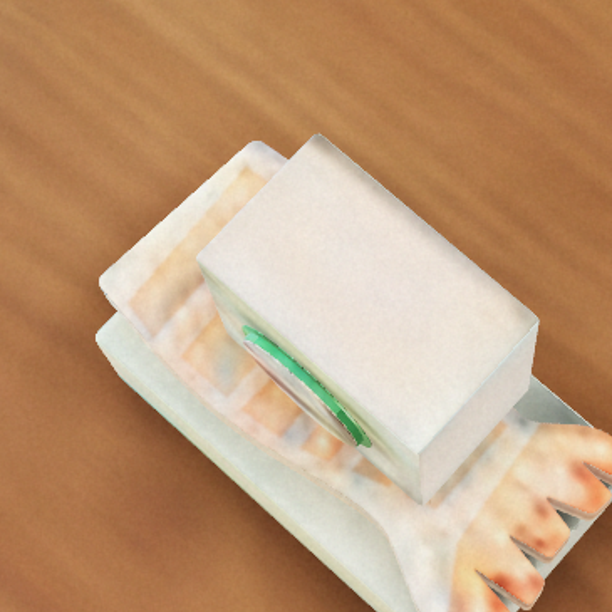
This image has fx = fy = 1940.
Which sits further from the lens, the white block at pixel (346, 352) or point (580, 306)?
=> Point (580, 306) is farther.
Tell me the distance from the viewpoint to point (150, 156).
=> Point (150, 156) sits about 11.9 inches away.
How far does the camera sit from point (228, 77)?
=> About 12.0 inches.
What is the depth value of point (119, 138)?
=> Close to 11.9 inches.
